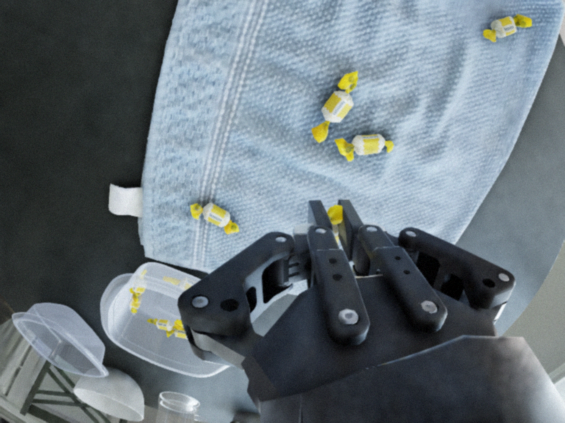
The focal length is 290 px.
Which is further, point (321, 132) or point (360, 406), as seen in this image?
point (321, 132)

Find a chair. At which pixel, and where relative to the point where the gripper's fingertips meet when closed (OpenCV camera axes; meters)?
[34, 412], offset (-1.003, 0.789, 0.437)

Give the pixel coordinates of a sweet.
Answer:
(501, 27)

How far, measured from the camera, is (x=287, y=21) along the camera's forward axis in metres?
0.18

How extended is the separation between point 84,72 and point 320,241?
245 mm

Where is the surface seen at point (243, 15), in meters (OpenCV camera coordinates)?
(-0.029, -0.143, 0.173)

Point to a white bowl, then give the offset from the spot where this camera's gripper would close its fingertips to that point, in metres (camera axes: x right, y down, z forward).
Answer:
(110,392), offset (-0.346, 0.334, 0.214)

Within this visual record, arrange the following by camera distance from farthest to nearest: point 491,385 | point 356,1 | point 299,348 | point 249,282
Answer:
point 356,1 → point 249,282 → point 299,348 → point 491,385

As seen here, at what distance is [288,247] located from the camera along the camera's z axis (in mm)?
116

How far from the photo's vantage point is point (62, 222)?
0.27 meters

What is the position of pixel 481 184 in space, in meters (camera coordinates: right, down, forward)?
(0.208, -0.028, 0.248)

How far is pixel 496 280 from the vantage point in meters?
0.09

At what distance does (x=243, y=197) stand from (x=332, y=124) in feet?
0.32

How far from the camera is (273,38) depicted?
0.600 ft

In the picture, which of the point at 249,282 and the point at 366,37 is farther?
the point at 366,37

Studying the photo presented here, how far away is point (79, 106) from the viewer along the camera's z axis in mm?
206

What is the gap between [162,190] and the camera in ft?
0.80

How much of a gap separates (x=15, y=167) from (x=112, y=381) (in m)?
0.42

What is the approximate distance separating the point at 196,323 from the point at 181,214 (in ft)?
0.63

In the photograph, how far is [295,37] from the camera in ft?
0.60

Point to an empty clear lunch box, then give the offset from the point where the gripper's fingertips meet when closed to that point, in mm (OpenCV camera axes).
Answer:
[70, 347], offset (-451, 271, 242)
